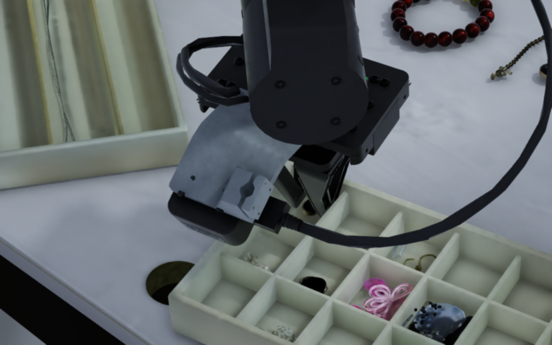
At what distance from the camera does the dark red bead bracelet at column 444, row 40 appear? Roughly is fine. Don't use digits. One hundred eleven centimetres.
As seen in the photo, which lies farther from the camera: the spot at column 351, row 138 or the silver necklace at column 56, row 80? The silver necklace at column 56, row 80.
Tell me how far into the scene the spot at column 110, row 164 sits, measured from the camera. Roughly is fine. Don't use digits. One hundred two centimetres.
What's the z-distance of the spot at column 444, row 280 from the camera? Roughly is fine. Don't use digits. Ninety-four centimetres.
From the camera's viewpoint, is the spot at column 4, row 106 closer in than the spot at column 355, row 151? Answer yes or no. No.
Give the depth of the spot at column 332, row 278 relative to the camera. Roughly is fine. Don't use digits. Ninety-four centimetres.
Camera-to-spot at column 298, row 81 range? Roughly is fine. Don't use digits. Seventy-seven centimetres.
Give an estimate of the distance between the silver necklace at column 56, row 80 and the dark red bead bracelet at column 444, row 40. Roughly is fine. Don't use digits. Twenty-six centimetres.
